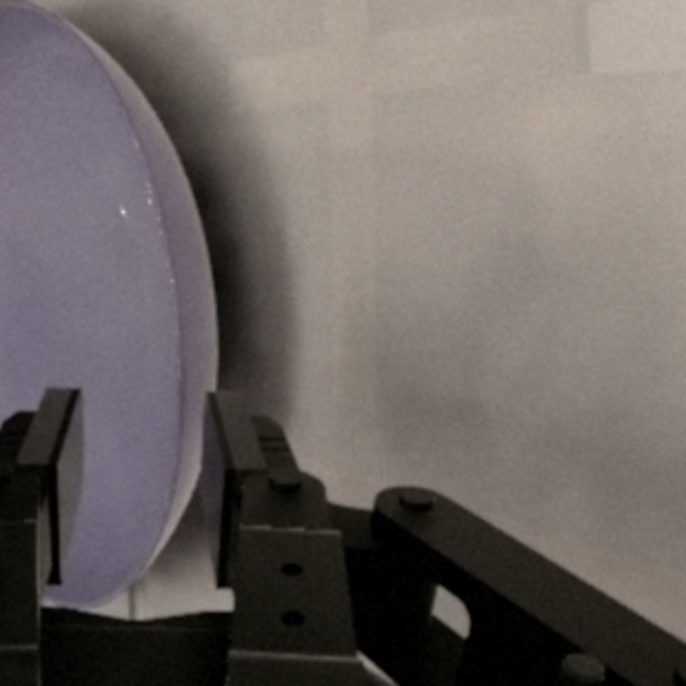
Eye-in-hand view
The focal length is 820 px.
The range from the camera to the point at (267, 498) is 113mm.
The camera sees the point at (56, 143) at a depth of 251mm.
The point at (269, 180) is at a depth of 195mm.
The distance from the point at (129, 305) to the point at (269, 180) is 67mm.
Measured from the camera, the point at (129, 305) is 236mm away.
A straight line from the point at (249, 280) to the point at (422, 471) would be 66mm long.
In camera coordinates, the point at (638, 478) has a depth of 144mm.
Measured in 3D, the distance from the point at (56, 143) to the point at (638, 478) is 203mm.
